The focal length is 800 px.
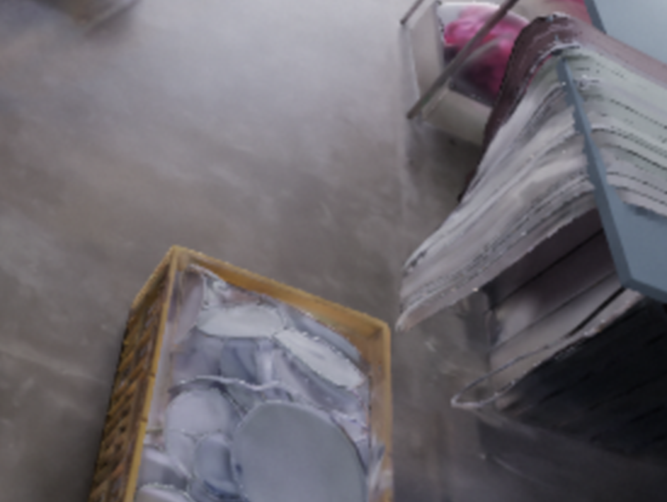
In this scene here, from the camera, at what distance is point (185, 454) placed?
139.7 cm

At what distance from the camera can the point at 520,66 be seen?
194.2 centimetres

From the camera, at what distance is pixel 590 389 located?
217.0 cm

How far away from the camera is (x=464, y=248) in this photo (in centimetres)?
188.0

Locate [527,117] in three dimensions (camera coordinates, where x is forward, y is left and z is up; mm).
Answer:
(1873, -414, 299)

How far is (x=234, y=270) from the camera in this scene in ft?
5.51

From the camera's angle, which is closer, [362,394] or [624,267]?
[624,267]

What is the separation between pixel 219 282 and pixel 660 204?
84.9 centimetres

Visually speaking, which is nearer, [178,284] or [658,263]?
[658,263]

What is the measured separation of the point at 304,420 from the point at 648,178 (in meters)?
0.80

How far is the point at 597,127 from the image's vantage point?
1674 millimetres

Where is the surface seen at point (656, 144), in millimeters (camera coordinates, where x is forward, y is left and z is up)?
(1738, -622, 217)

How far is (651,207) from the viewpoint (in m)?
1.60

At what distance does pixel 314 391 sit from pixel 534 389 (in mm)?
823

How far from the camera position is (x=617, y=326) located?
2006 millimetres

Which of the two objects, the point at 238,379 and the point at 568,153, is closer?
the point at 238,379

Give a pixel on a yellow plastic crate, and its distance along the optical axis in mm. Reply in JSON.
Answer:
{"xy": [124, 423], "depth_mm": 1499}

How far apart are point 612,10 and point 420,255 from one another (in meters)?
0.75
